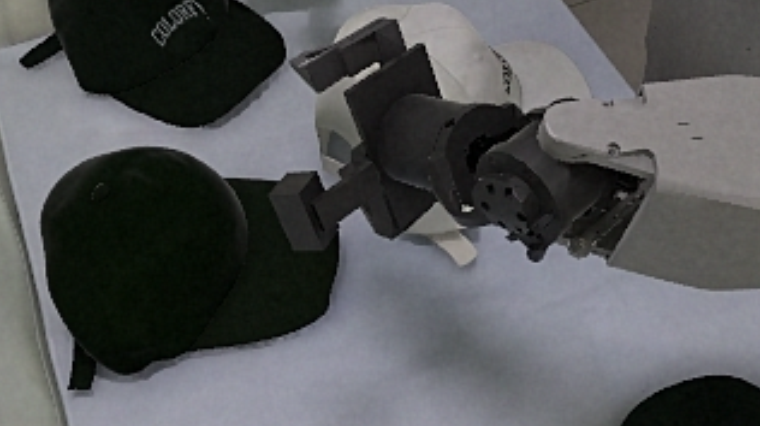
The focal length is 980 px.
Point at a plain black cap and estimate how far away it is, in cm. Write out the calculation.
Pixel: (145, 285)
Edges: (158, 147), (213, 348)
Size in pixels = sqrt((213 - 158)^2 + (348 - 147)^2) = 208 px
Actual size ≈ 17.4 cm
Distance from the camera = focal length * actual size / size in pixels = 980 * 17.4 / 208 = 82.0 cm
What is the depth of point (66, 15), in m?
0.98
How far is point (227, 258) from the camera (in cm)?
81.4
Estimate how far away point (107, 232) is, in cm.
76.8
